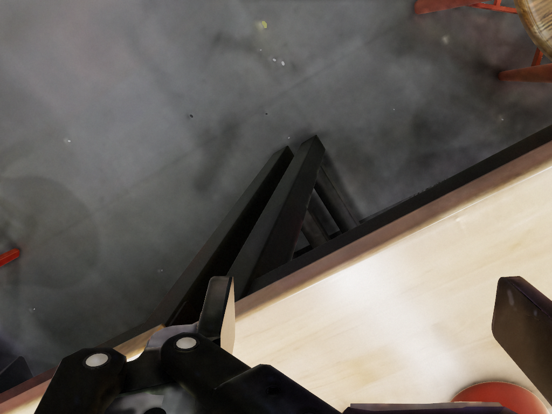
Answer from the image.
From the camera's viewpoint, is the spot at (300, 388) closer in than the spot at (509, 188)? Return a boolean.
True
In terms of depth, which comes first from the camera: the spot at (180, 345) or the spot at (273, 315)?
The spot at (180, 345)
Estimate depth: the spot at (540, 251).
~33.2 cm
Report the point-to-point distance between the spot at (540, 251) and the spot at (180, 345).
~30.5 cm
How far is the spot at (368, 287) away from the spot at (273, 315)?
~7.9 cm
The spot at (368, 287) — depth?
~36.2 cm
